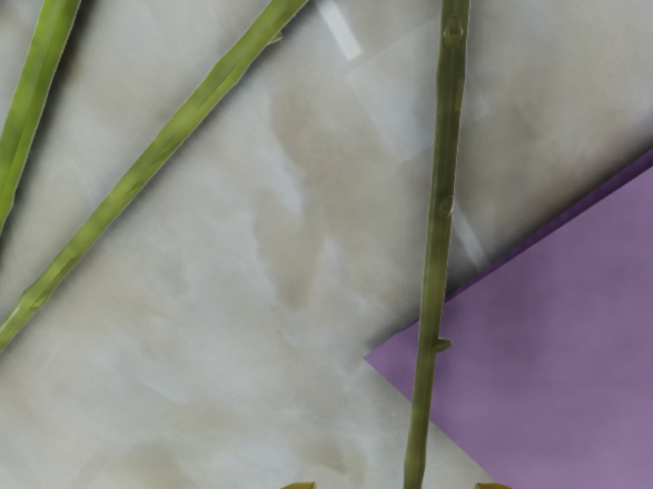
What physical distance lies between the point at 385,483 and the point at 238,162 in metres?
0.101

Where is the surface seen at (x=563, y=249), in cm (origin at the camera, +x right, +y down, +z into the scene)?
(4.9, 0.1, 8.2)

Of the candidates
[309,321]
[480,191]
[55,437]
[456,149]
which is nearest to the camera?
[456,149]

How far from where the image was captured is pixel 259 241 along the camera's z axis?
10.1cm

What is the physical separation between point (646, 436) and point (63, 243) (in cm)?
15.1

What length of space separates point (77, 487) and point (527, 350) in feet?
0.473

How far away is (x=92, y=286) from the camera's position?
4.54 inches

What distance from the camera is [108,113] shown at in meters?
0.094

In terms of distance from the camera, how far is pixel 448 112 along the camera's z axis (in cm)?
5.8

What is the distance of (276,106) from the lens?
0.086 m

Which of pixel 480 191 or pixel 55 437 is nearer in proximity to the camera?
pixel 480 191

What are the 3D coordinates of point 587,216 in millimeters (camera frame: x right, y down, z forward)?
(52, -6, 77)

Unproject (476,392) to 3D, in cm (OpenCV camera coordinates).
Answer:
(3.8, 3.6, 10.5)

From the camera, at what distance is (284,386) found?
11.9cm

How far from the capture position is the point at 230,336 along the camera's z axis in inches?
4.53

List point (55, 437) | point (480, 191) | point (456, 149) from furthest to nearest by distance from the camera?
1. point (55, 437)
2. point (480, 191)
3. point (456, 149)

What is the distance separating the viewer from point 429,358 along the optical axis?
80mm

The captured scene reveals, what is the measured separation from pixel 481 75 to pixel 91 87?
82mm

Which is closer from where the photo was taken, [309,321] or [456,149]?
[456,149]

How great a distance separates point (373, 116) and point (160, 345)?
83mm

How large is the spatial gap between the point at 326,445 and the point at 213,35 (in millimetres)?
110

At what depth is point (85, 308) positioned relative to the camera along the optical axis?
0.119 metres
